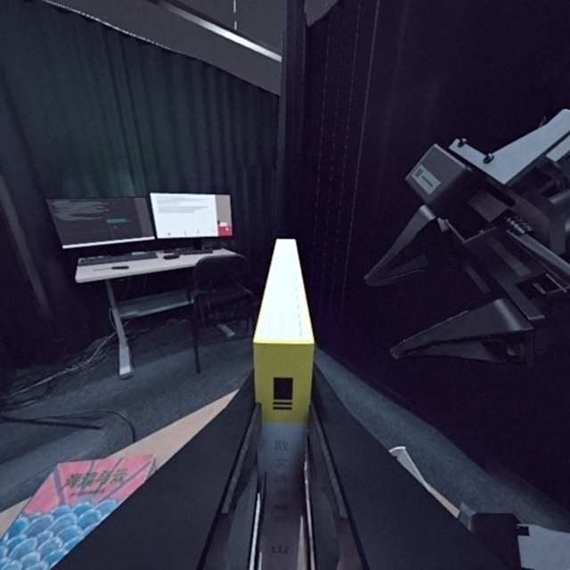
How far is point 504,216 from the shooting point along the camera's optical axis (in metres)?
0.104

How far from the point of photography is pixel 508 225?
0.103 m

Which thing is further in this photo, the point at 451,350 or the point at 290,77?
the point at 290,77

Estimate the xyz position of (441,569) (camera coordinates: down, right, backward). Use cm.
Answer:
(3.4, 1.8, -2.7)

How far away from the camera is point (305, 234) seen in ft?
6.198

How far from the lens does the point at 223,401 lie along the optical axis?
23.88 inches

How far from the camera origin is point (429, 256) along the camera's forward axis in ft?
0.706

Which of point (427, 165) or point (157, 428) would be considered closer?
point (427, 165)

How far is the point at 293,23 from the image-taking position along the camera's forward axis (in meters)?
1.254

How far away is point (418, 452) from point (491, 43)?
1686 mm

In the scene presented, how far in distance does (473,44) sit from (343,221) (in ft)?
2.816

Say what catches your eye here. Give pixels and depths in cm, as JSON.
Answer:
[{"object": "yellow book", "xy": [288, 324], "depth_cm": 6.3}]

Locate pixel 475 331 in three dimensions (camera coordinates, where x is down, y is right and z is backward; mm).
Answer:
(27, 111, -136)

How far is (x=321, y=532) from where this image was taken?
0.062 meters

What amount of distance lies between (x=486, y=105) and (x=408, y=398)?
4.386 ft

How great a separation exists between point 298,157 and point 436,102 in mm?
772

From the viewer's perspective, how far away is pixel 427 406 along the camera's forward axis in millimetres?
1191

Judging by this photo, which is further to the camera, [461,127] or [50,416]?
[50,416]
